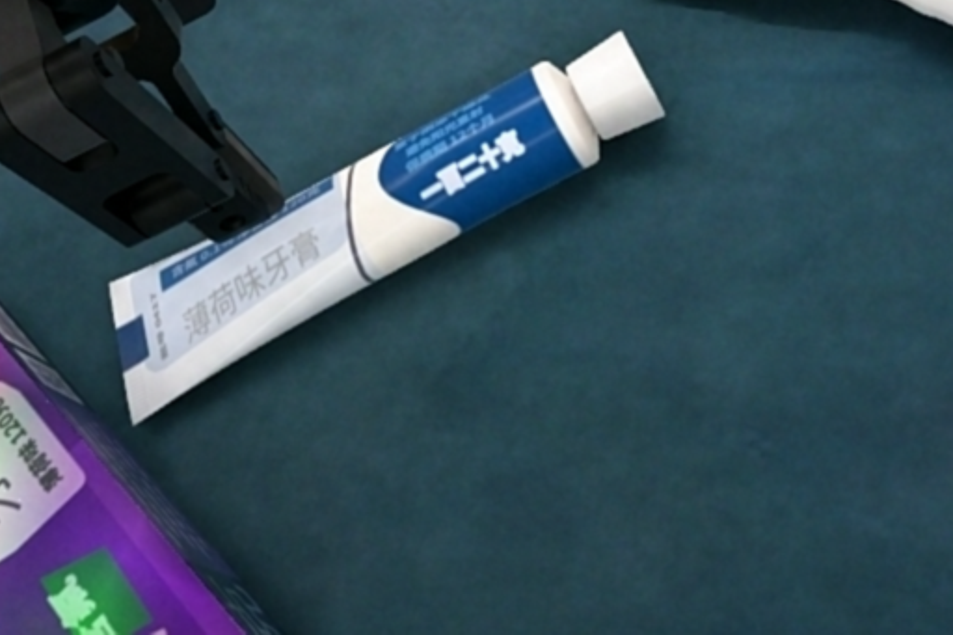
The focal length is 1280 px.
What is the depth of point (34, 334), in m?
0.453
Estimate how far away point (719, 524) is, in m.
0.362
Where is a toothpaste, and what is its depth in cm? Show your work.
Pixel: (250, 278)
Edge pixels: (121, 354), (576, 95)
Size in pixels = sqrt((576 - 121)^2 + (354 - 95)^2) = 524 px
True size ≈ 17.7 cm
Distance = focal length * true size / size in pixels = 1280 * 17.7 / 524 = 43.2 cm
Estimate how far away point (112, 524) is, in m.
0.369
